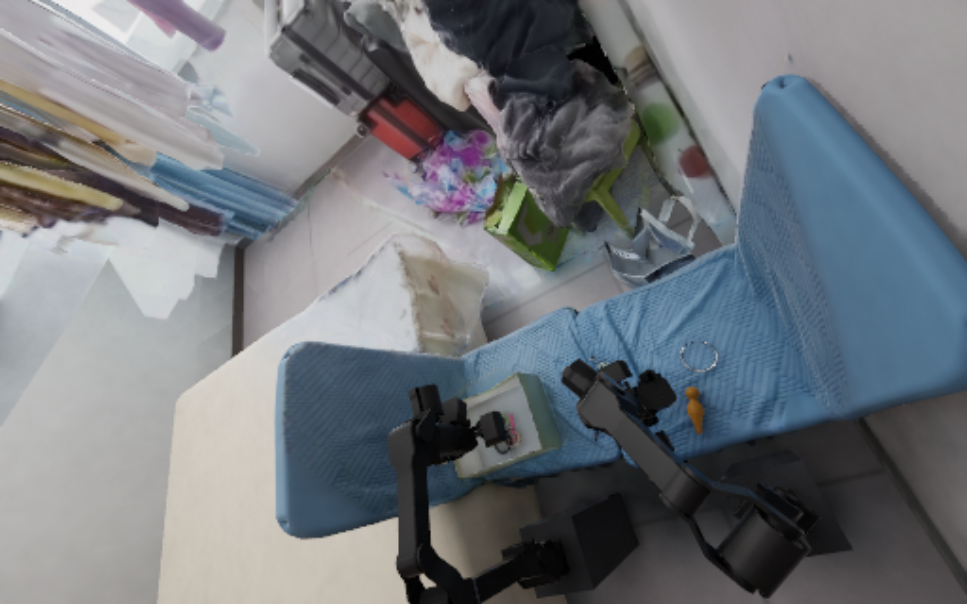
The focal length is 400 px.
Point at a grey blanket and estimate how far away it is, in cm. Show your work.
Position in the image: (578, 136)
Edge pixels: (519, 180), (627, 95)
Size in the image = sqrt((627 - 519)^2 + (180 - 95)^2) = 137 px
Real size ≈ 34.9 cm
Distance from the camera = focal length * real size / size in the image = 400 * 34.9 / 137 = 101.9 cm
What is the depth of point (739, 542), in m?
0.419
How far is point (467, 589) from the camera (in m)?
0.600
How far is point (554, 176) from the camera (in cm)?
103.5
